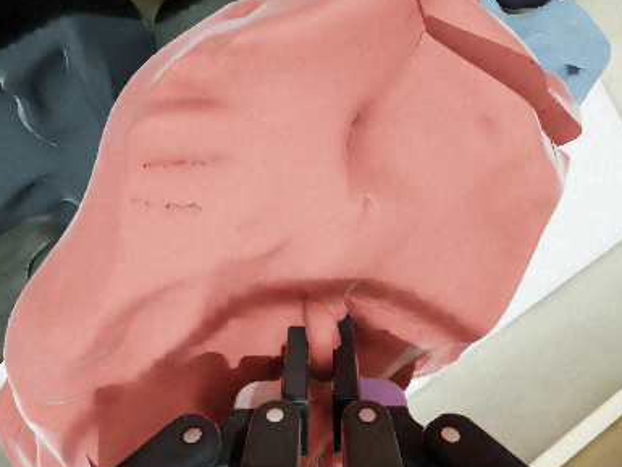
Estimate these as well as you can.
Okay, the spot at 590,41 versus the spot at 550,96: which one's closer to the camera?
the spot at 550,96
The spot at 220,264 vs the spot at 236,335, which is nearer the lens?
the spot at 220,264
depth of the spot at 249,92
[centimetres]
11.6 cm
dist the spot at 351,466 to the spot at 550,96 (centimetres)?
13.7 cm
